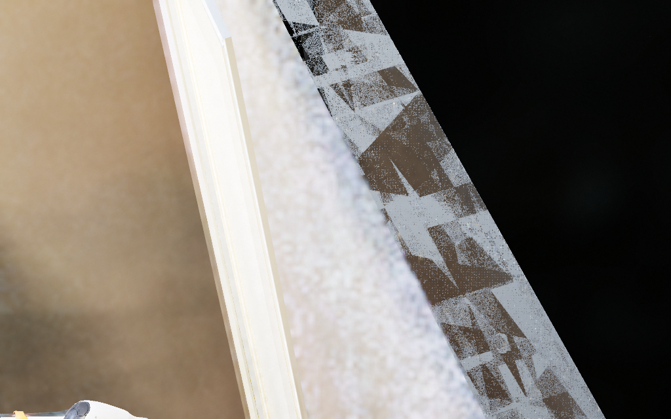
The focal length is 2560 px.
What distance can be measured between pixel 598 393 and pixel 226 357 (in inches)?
54.92

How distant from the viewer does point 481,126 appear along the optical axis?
3857 mm

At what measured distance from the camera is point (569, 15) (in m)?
3.778

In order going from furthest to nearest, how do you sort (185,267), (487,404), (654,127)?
(185,267)
(654,127)
(487,404)

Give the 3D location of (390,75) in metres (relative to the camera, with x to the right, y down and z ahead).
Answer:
(0.072, -0.174, 3.312)

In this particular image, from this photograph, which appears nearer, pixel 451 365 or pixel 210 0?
pixel 451 365

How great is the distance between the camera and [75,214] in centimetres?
515.0

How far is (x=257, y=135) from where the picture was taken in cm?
390.6

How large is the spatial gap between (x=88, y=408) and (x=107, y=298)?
108.0 cm

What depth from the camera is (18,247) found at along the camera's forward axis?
16.925ft

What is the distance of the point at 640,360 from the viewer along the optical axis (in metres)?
4.265

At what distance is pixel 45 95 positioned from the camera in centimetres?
495.4

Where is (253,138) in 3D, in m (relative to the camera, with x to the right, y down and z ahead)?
(-0.128, -0.111, 3.973)

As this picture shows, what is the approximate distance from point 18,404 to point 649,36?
2.052 meters

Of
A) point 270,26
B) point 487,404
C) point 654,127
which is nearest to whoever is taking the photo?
point 487,404

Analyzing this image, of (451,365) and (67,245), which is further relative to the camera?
(67,245)

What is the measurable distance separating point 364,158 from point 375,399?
401mm

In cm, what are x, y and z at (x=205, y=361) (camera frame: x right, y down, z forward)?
(-28.0, 32.7, 549.5)

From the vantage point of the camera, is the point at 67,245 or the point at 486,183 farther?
the point at 67,245

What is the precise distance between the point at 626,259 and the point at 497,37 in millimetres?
536

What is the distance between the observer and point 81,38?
489.8 centimetres

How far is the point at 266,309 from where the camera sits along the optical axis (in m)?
4.599

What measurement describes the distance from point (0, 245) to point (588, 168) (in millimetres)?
1589
